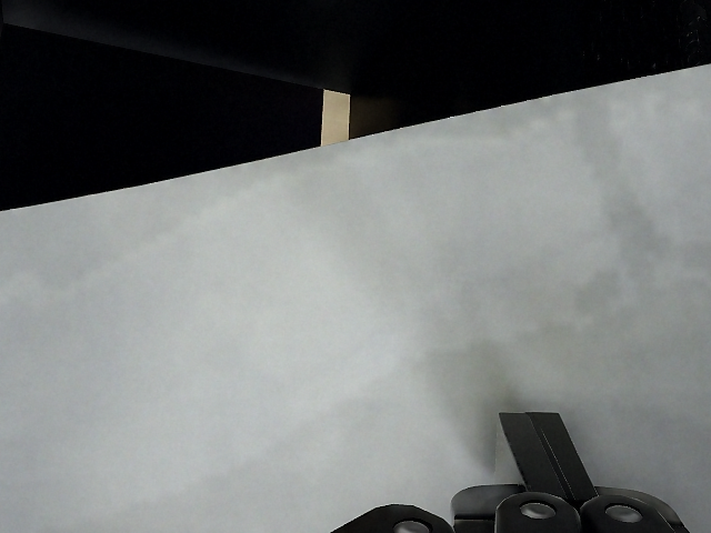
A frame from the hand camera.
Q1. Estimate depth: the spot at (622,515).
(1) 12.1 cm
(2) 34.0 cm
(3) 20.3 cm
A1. (1) 12.1 cm

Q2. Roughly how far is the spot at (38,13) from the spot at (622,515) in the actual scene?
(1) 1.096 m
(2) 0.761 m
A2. (2) 0.761 m

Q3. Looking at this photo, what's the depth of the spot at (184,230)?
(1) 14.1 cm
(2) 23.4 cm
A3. (2) 23.4 cm

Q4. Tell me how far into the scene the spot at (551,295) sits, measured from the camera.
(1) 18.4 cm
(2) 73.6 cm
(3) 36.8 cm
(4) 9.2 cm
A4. (1) 18.4 cm

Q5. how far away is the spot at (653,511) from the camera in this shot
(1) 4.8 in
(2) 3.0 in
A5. (1) 4.8 in

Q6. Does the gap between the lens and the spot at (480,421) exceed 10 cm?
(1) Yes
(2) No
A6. (1) Yes

